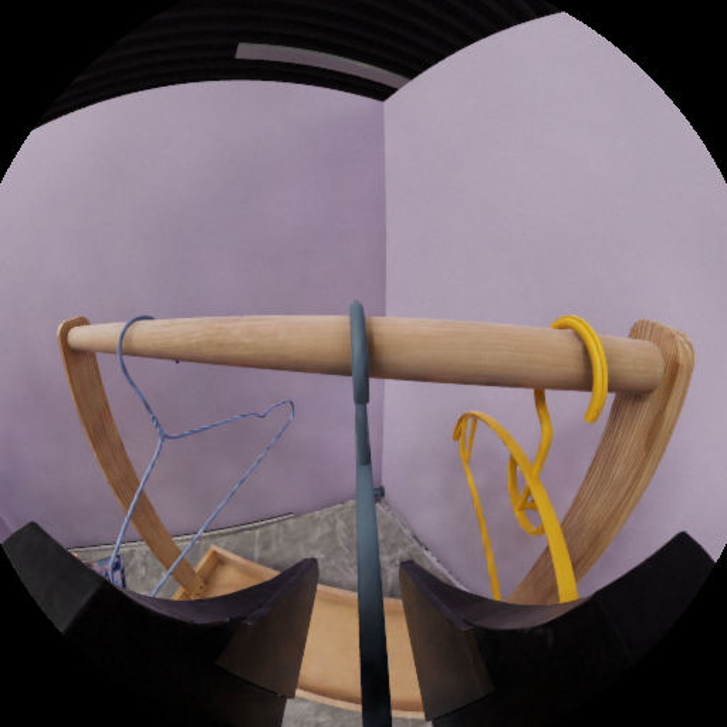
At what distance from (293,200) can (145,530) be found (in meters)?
0.62

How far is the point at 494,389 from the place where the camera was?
14.31 inches

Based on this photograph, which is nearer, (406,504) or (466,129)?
(466,129)

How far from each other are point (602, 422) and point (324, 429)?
533 mm

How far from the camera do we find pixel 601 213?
0.19 meters

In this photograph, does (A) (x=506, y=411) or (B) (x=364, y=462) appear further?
(A) (x=506, y=411)

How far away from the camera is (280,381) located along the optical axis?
533 millimetres

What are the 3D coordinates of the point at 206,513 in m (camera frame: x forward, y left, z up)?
(0.538, 0.382, -0.365)

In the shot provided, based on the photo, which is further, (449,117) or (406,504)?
(406,504)

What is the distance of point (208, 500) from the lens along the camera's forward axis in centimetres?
53.1

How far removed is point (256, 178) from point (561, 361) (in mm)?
515

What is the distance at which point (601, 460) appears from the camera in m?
0.12

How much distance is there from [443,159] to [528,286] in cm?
25.0

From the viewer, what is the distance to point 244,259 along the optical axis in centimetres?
43.2

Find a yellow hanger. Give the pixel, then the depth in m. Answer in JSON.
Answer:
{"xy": [540, 501], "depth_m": 0.111}

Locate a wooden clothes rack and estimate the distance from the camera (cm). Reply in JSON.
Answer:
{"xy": [636, 361], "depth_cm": 8.4}

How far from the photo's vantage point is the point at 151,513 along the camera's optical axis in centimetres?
30.9

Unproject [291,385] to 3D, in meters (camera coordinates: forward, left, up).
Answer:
(0.547, 0.144, -0.044)

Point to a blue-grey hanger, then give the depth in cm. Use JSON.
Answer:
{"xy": [369, 591], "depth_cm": 8.5}

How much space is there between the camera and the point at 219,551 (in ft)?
1.52
